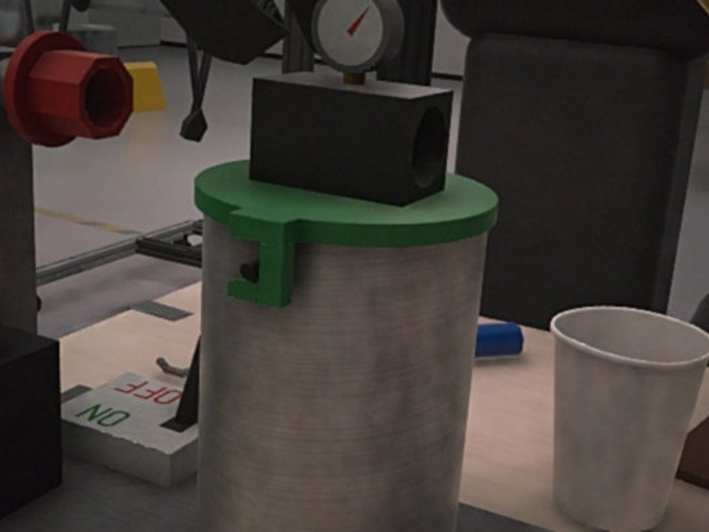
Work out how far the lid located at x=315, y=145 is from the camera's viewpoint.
14.0 inches.
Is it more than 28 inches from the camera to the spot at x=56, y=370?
Nope.
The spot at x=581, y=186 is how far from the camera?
30.4 inches.
